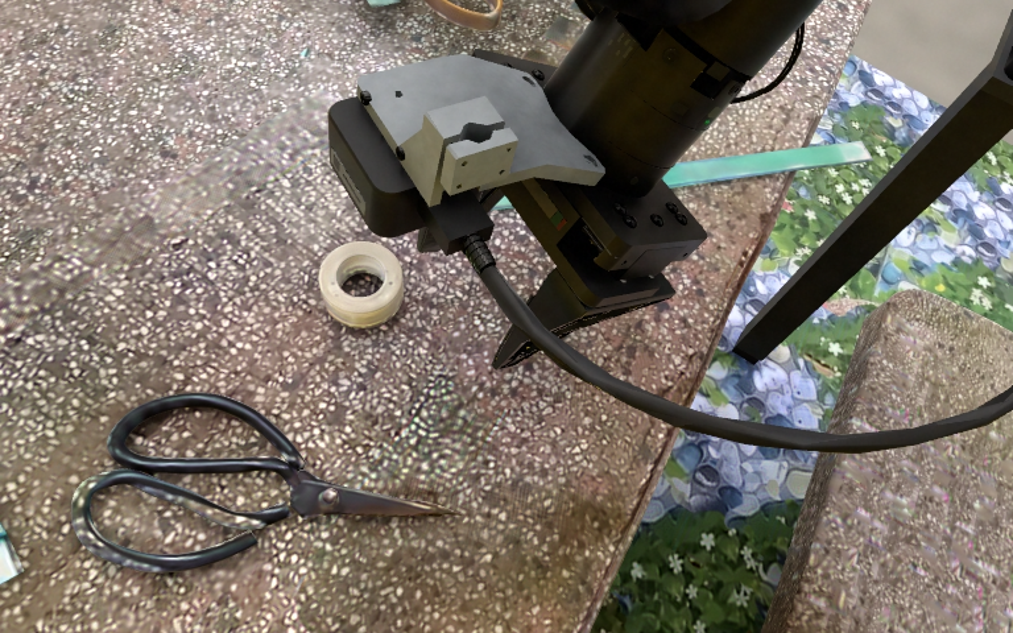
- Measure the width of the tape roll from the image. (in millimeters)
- roughly 41 mm
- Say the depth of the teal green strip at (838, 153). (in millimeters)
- Roughly 449 mm from the viewpoint.
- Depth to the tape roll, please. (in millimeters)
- 340 mm or so.
